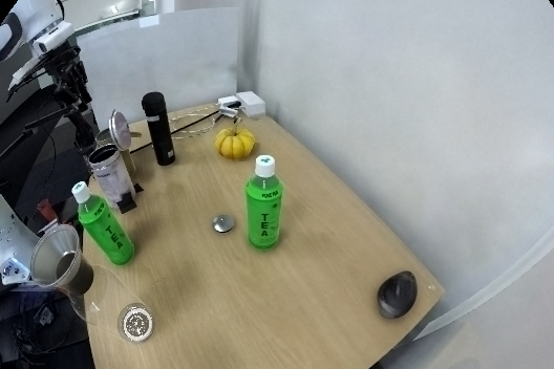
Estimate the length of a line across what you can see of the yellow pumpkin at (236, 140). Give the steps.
Physical span ~ 11.1 cm
Opposite edges: (221, 155), (247, 131)
Span in the image = sqrt((247 - 221)**2 + (155 - 131)**2) = 35 px
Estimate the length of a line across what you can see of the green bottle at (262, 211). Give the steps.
Physical span ~ 6.2 cm
Opposite edges: (246, 211), (280, 211)
Span in the image = 280 - 246 = 34 px
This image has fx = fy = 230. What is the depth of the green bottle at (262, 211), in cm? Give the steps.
Depth = focal length * physical span / span in the image = 230 * 6.2 / 34 = 41.9 cm
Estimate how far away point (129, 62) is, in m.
0.683
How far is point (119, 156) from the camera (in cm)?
45.9
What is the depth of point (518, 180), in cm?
29.2
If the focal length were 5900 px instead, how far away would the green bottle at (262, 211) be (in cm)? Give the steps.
Depth = focal length * physical span / span in the image = 5900 * 6.2 / 34 = 1075.9 cm
